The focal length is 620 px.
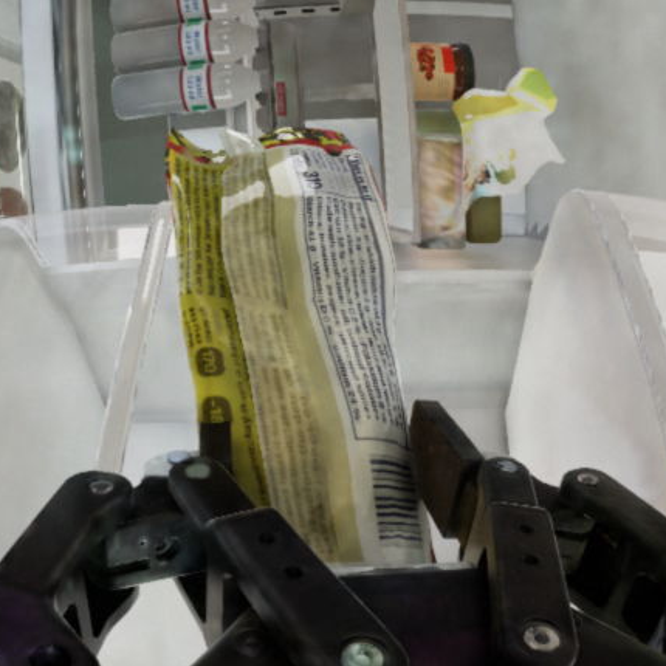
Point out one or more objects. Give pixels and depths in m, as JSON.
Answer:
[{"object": "water bottles", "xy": [226, 31], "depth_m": 0.722}, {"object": "water bottle", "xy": [140, 95], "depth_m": 0.730}]

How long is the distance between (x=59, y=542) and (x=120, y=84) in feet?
2.532

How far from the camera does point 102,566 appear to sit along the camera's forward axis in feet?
0.350

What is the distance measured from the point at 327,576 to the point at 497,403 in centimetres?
33.3

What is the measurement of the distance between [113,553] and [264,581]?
0.040 metres

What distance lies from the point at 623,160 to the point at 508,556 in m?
0.696

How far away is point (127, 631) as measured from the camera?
0.321 metres

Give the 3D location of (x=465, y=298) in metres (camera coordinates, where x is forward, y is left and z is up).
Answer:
(0.339, -0.074, 0.020)

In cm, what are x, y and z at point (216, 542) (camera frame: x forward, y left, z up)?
(9.2, 1.8, -3.3)

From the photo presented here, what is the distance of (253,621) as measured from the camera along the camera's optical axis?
0.080 meters

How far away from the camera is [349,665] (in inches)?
2.55

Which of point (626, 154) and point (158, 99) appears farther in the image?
point (158, 99)

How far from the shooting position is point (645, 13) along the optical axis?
0.548 m

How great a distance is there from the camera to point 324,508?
13.8cm

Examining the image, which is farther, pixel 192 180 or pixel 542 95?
pixel 542 95

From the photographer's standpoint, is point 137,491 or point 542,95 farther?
point 542,95

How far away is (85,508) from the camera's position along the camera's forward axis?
0.096 meters

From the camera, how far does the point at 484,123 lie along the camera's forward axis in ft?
1.936
